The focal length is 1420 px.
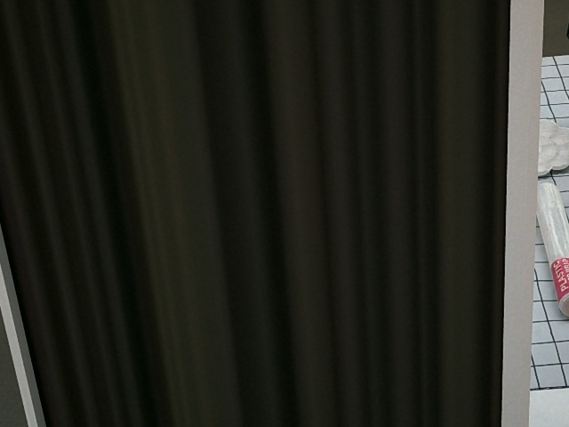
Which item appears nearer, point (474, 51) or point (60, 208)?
point (474, 51)

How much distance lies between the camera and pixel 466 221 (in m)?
1.18

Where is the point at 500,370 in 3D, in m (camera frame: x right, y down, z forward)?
(0.191, 0.139, 1.258)

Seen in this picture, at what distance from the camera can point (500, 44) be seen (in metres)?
1.07

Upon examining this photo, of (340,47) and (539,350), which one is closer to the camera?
(340,47)

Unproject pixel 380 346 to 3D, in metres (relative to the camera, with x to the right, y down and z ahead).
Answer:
(0.086, 0.120, 1.280)

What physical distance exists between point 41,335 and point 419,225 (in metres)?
0.42

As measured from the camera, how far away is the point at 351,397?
132.5 centimetres

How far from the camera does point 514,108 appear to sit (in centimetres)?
109.3

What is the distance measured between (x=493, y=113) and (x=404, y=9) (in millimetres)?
110

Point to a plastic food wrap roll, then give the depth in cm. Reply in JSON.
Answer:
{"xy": [564, 253], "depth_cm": 215.4}

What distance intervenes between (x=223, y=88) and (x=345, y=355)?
11.26 inches

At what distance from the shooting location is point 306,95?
3.771 ft

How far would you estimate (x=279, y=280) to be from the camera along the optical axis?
1271 millimetres

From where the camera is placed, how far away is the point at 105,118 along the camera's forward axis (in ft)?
4.00

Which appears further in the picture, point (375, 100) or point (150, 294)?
point (150, 294)

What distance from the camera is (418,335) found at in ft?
4.14

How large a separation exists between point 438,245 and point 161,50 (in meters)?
0.28
